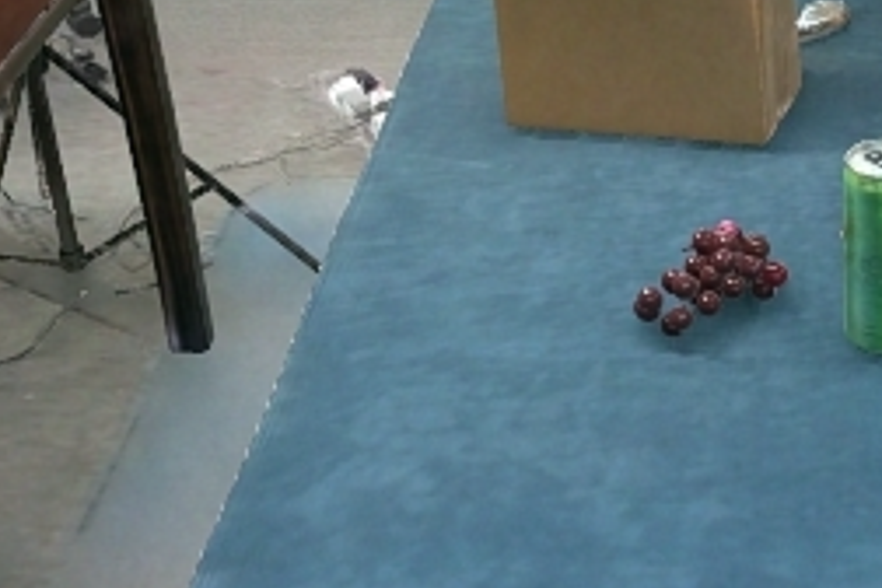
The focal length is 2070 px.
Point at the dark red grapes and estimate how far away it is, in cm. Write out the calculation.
Location: (719, 278)
Edges: (692, 245), (766, 300)
Span in pixels = sqrt((766 - 692)^2 + (300 - 245)^2) = 92 px
True span ≈ 7.2 cm
Distance from the camera = focal length * true span / span in pixels = 2070 * 7.2 / 92 = 162.0 cm
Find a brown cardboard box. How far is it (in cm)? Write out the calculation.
Location: (628, 1)
Edges: (497, 14), (797, 31)
Span in pixels = sqrt((797 - 497)^2 + (31 - 14)^2) = 300 px
True span ≈ 25.8 cm
Distance from the camera = focal length * true span / span in pixels = 2070 * 25.8 / 300 = 178.0 cm
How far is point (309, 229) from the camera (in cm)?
323.9
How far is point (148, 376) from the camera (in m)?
2.892
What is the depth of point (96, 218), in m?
3.313
